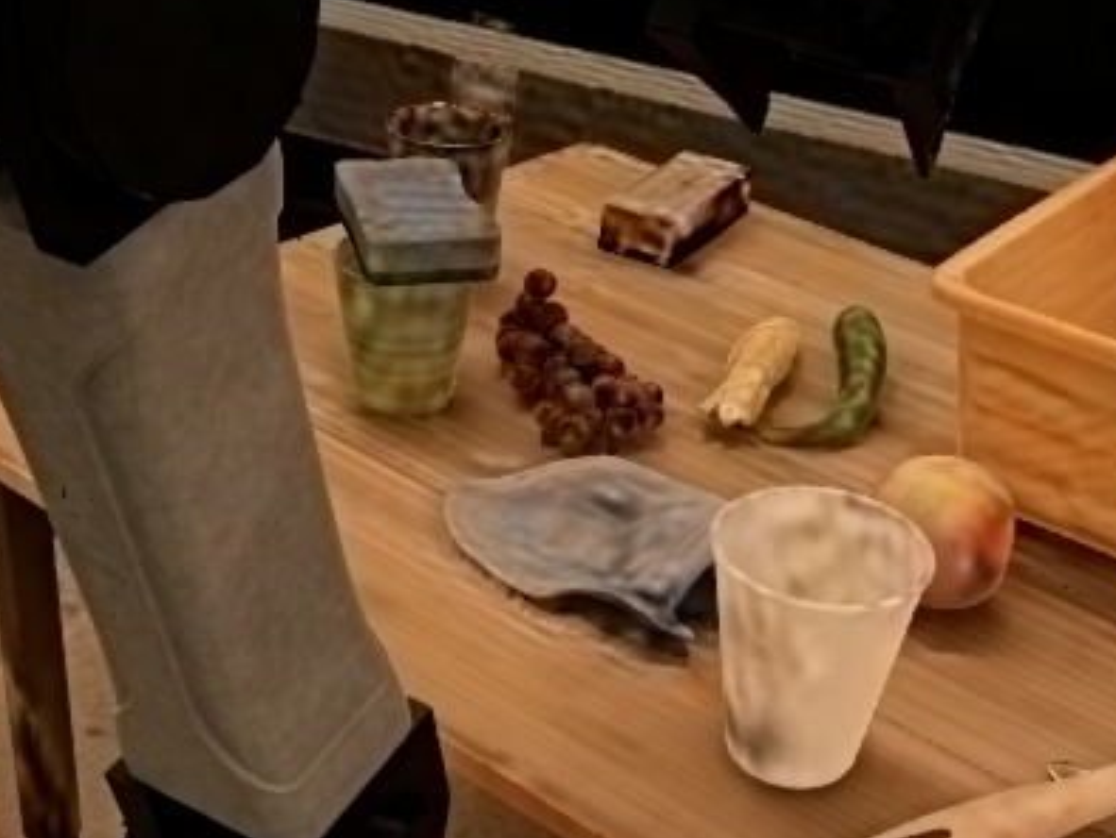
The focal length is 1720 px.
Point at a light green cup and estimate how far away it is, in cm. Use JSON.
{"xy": [423, 341], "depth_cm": 89.7}
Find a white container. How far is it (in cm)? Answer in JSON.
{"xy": [828, 593], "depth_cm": 71.6}
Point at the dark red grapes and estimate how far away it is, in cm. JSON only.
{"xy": [559, 352], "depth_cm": 93.7}
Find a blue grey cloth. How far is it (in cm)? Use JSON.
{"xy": [536, 527], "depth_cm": 83.4}
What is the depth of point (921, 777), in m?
0.710
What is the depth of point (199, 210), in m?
0.331
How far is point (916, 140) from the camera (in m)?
0.644
